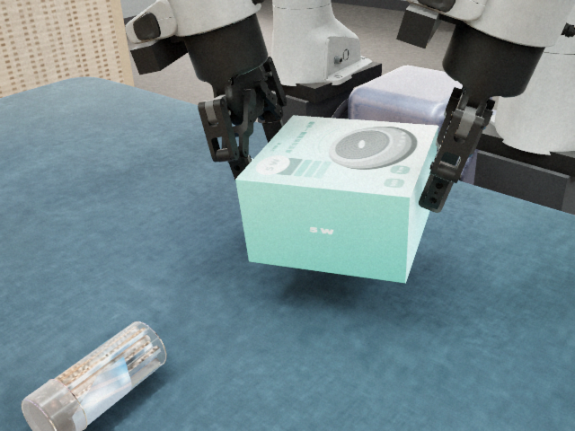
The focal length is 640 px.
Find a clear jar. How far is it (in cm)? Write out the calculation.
Pixel: (119, 367)
Edge pixels: (75, 398), (158, 336)
Apparent span = sqrt((158 - 75)^2 + (398 - 336)^2) = 104 px
True span ≈ 8.9 cm
Depth = focal length * true span / apparent span = 640 * 8.9 / 104 = 54.8 cm
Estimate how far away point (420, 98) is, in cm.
110.5
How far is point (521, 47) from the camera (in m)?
0.504
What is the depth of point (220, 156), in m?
0.608
